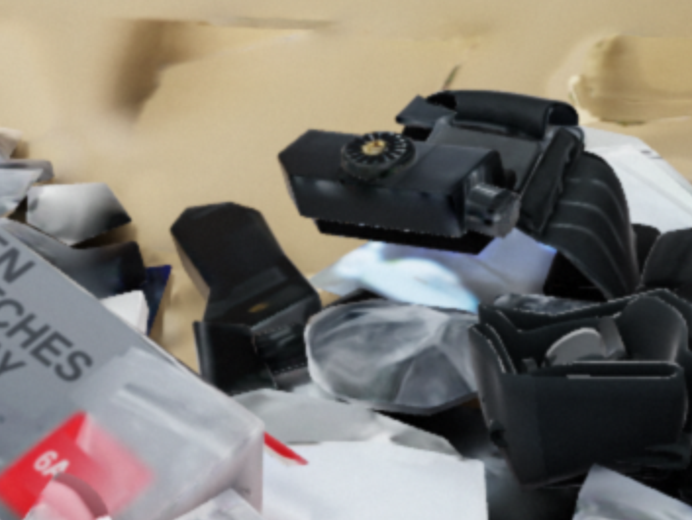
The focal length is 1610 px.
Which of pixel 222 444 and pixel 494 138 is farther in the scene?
pixel 494 138

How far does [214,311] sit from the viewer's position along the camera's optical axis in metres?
0.507

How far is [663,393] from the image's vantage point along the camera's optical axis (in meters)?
0.373

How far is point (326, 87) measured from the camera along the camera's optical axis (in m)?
0.638

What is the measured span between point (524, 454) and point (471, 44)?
27.8 centimetres

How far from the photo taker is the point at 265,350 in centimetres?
47.4

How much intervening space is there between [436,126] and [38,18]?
0.869 ft

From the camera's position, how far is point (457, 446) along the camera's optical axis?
47.2 centimetres

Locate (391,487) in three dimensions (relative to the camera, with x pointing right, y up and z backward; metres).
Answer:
(0.011, -0.056, -0.393)

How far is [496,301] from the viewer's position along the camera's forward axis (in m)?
0.481

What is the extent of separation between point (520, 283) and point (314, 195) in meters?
0.077

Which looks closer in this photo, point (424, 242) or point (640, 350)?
point (640, 350)

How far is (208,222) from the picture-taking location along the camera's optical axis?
556 mm

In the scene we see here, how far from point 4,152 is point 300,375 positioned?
0.635 ft

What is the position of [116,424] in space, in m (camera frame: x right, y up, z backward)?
(-0.046, -0.033, -0.323)

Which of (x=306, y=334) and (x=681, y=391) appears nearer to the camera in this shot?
(x=681, y=391)

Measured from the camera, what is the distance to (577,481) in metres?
0.408
